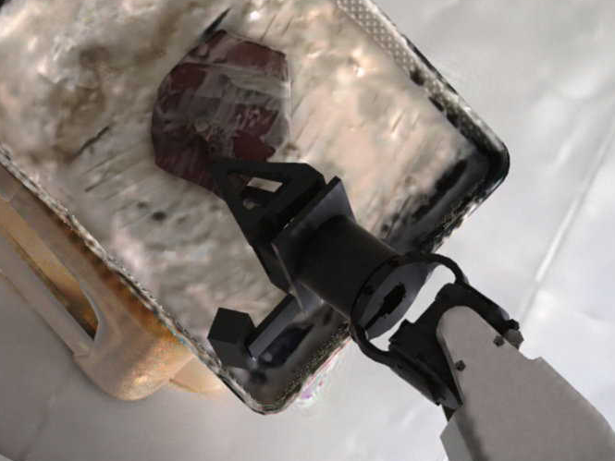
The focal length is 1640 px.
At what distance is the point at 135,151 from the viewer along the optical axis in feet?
4.00

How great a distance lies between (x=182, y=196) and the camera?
4.001 ft

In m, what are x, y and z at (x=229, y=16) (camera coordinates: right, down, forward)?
(-0.059, -0.162, 1.238)

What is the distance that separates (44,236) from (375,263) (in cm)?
32.6

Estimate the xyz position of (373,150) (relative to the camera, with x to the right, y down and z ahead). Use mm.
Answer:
(50, -61, 1243)

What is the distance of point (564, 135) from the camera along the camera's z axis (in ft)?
5.85

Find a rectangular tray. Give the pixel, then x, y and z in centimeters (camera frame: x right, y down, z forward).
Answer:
(414, 59), at (7.9, -12.7, 121.7)

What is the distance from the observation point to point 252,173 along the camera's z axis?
115.8 centimetres

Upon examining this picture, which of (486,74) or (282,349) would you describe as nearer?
(282,349)

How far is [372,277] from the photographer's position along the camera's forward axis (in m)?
1.09

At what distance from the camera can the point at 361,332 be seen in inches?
42.96

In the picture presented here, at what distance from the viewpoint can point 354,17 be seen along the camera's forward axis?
48.69 inches

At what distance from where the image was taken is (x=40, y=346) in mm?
1667

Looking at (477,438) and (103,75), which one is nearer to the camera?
(477,438)

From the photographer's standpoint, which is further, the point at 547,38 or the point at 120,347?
the point at 547,38

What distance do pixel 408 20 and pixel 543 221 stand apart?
261 mm

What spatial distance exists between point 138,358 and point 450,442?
0.38 m

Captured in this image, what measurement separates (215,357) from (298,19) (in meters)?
0.26
